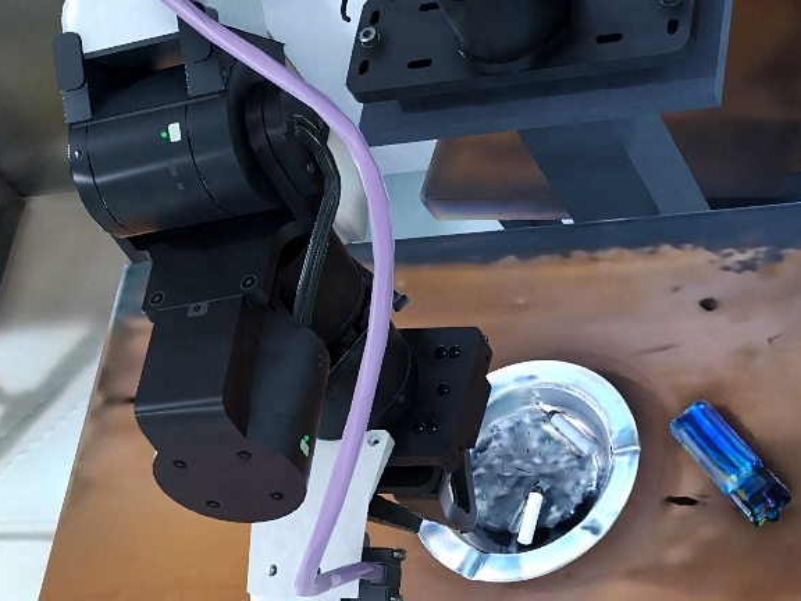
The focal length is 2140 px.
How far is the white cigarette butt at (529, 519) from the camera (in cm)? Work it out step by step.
Physical size ≈ 3.0 cm
Endpoints: (523, 543), (538, 485)
Apparent size = sqrt((538 - 523)^2 + (543 - 485)^2) = 60 px
Distance from the camera = focal length * physical size / apparent size = 2140 * 3.0 / 60 = 107.0 cm
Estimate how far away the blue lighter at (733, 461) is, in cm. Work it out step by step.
Physical size ≈ 2.3 cm
Endpoints: (713, 481), (749, 448)
Apparent size = sqrt((749 - 713)^2 + (481 - 448)^2) = 49 px
Distance from the camera = focal length * physical size / apparent size = 2140 * 2.3 / 49 = 100.4 cm
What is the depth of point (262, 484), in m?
0.773
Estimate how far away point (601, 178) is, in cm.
124.8
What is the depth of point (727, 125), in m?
1.504
